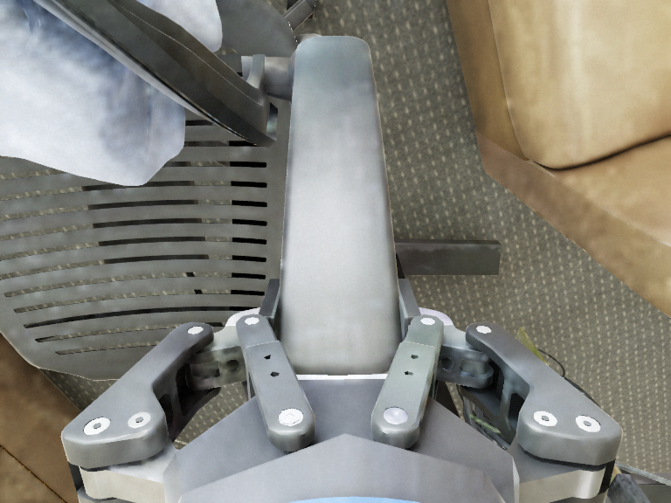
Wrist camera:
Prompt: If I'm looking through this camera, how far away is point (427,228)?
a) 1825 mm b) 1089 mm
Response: b

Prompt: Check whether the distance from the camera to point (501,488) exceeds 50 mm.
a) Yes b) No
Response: a

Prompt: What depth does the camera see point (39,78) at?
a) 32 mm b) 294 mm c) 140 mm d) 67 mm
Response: c

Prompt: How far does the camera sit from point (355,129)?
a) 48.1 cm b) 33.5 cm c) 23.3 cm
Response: c

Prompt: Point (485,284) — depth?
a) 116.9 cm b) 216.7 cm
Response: a

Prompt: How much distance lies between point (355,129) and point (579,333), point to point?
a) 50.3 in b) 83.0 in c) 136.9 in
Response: a

